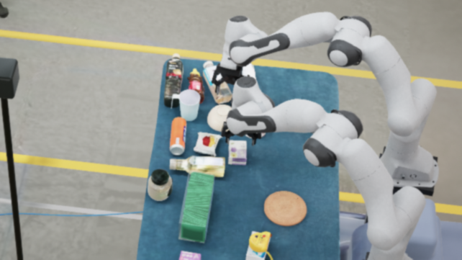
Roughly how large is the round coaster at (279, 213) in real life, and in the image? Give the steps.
Physical size: about 15.3 cm
Edges: (264, 208), (306, 208)
Size in the image = 306 - 264 = 42 px
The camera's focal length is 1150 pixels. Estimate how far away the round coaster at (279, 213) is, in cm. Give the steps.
Depth = focal length * physical size / size in the image = 1150 * 15.3 / 42 = 418.9 cm
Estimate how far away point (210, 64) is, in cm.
460.3
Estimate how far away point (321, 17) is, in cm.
398.9
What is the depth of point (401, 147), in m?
4.126
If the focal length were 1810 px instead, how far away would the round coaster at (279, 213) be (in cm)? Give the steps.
Depth = focal length * physical size / size in the image = 1810 * 15.3 / 42 = 659.4 cm
